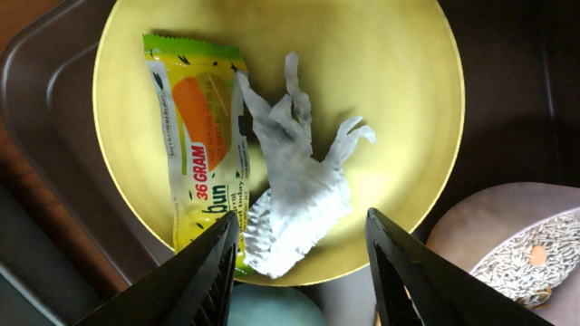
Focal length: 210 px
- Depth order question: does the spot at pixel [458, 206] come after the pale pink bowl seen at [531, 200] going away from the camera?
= Yes
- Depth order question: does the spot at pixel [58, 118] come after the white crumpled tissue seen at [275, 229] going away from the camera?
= Yes
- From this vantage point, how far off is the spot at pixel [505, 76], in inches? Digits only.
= 4.7
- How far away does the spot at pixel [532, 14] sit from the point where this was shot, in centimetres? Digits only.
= 11.0
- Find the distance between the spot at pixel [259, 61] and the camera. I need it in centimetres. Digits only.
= 11.8
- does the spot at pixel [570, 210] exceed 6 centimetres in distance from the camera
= Yes
